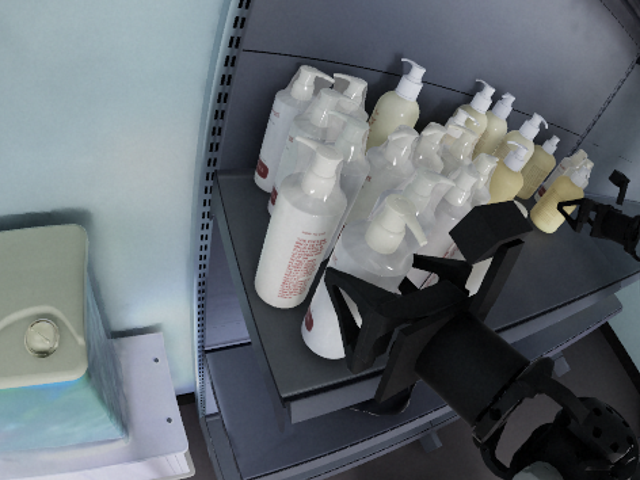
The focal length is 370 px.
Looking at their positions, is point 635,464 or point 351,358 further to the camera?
point 351,358

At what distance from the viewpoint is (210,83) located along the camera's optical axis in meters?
0.428

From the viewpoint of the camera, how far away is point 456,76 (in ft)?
1.739

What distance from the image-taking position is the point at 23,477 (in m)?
0.495

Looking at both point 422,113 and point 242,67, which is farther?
point 422,113

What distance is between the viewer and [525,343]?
1.144 metres

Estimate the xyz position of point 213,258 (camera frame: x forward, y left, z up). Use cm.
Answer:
(64.5, 19.0, -3.0)

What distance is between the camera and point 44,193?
1.635 feet

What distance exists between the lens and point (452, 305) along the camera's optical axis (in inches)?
8.67

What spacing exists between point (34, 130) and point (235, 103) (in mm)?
313

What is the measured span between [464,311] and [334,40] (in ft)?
1.216

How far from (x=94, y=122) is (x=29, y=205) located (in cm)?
19.5

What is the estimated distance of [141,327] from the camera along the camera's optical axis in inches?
33.86

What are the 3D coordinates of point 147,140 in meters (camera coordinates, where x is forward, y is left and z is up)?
(0.526, 0.271, 0.157)

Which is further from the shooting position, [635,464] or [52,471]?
[52,471]

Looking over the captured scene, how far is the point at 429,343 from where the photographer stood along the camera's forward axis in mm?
214

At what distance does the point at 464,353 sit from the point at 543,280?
1.588 feet
